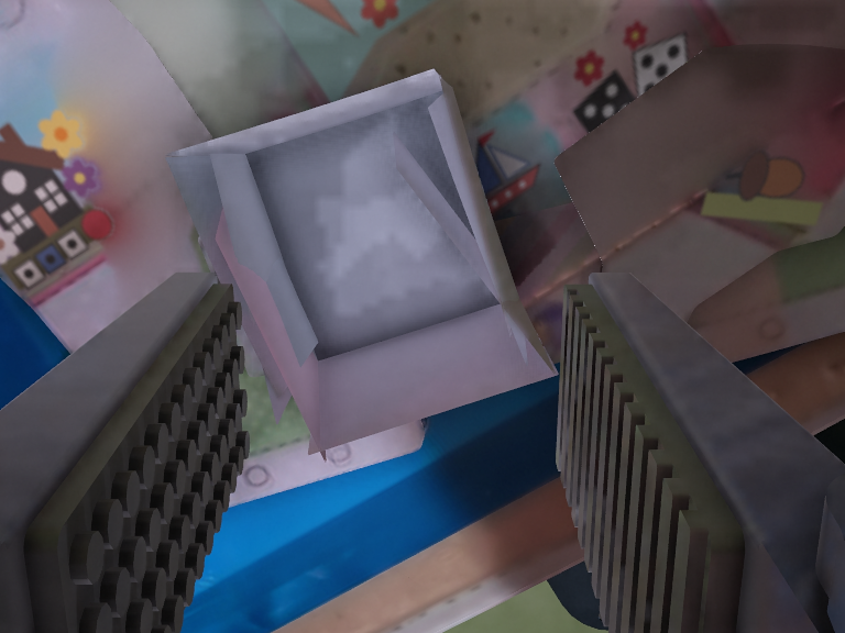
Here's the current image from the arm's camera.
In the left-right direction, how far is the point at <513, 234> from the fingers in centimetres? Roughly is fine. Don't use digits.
right: two centimetres
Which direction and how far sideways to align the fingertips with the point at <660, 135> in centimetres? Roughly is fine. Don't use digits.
right: five centimetres
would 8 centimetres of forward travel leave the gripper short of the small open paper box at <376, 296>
yep
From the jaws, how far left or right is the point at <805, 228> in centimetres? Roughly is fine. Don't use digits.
right: nine centimetres
